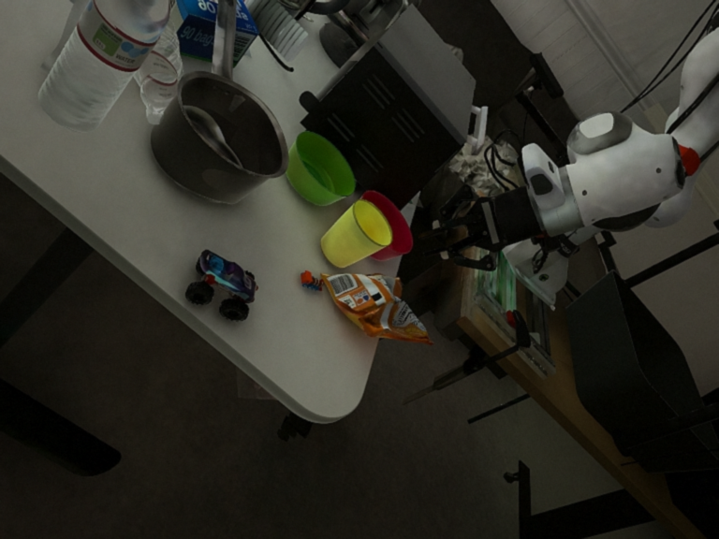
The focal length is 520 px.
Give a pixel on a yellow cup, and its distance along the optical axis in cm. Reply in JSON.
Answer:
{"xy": [355, 242], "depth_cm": 70.8}

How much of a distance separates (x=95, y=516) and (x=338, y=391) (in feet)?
2.446

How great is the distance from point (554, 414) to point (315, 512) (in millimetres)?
706

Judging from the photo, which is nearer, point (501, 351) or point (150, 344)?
point (501, 351)

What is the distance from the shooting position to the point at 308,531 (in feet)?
4.552

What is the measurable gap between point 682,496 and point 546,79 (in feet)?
4.146

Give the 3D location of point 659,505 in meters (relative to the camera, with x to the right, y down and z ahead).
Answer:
(0.732, 0.577, 1.275)

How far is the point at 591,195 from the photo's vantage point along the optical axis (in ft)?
2.202

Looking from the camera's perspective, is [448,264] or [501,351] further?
[448,264]

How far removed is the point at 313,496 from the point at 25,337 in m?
0.832

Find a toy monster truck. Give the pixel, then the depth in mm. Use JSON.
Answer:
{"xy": [229, 270], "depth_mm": 536}

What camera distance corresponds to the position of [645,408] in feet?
3.923

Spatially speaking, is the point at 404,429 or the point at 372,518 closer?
the point at 372,518

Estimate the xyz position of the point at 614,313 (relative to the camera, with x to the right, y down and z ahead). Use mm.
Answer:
(657, 115, 1346)

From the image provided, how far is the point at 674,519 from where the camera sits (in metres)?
1.296

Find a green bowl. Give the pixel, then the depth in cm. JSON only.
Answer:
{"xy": [312, 155], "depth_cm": 84.5}

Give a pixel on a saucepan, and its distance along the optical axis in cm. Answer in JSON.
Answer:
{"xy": [218, 123], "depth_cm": 68.9}

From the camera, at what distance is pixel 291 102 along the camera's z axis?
2.983ft

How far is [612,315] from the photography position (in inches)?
53.05

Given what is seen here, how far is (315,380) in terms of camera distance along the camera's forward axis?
2.010 ft

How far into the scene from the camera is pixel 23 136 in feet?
1.632

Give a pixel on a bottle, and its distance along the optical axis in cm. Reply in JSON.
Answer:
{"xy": [108, 68], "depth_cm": 48.2}

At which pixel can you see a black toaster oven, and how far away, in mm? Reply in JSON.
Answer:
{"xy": [392, 81], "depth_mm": 778}
